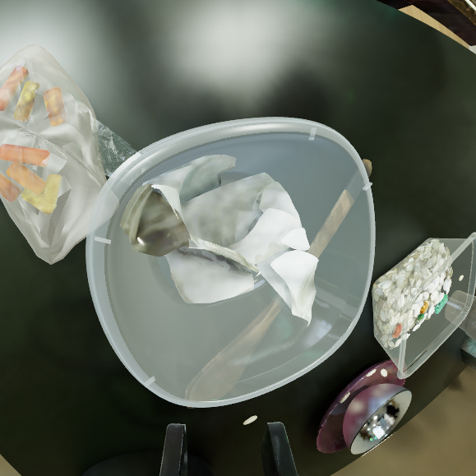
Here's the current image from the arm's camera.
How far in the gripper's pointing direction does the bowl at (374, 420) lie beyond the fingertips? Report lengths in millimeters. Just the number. 194
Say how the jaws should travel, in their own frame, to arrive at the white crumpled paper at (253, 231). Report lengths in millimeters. right: 24; up: 61; forward: 109
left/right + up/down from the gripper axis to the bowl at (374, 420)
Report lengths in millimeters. right: 266; down: 259
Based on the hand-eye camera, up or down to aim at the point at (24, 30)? up
